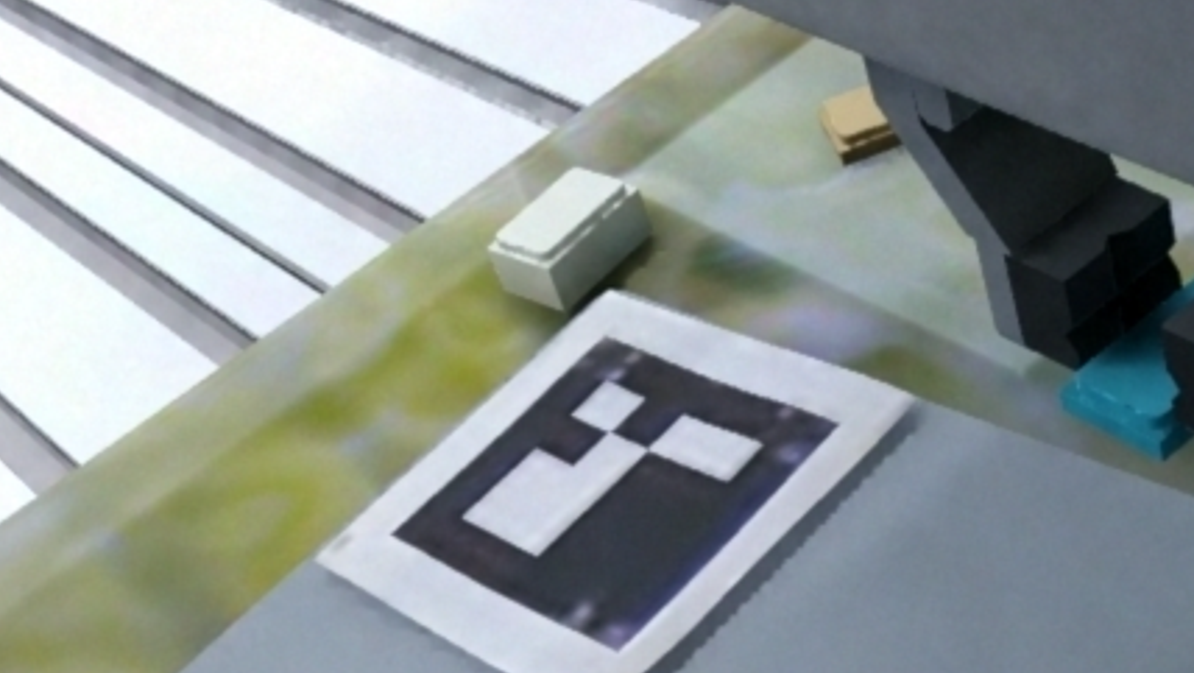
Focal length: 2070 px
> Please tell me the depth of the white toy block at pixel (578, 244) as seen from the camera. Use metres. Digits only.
0.354
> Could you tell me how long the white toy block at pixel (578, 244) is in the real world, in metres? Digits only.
0.028
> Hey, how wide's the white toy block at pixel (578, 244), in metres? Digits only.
0.018
